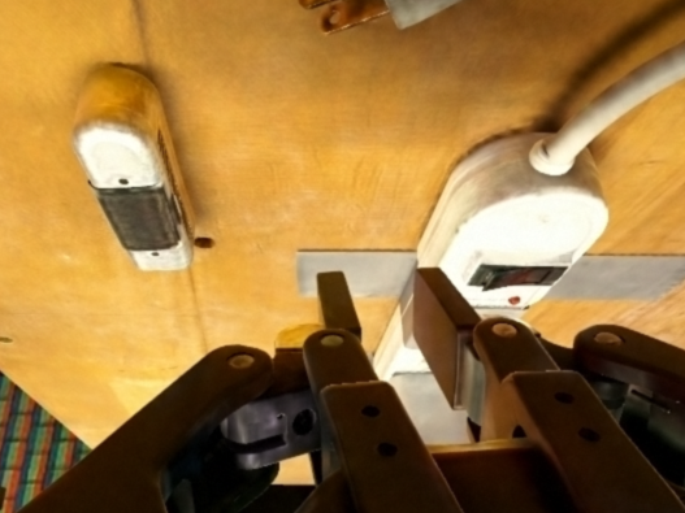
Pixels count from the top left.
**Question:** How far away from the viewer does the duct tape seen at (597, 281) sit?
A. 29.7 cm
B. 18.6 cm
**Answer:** A. 29.7 cm

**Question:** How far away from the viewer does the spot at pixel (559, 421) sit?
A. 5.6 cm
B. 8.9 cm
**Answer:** B. 8.9 cm

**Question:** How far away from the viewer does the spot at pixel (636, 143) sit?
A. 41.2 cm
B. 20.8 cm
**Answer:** B. 20.8 cm

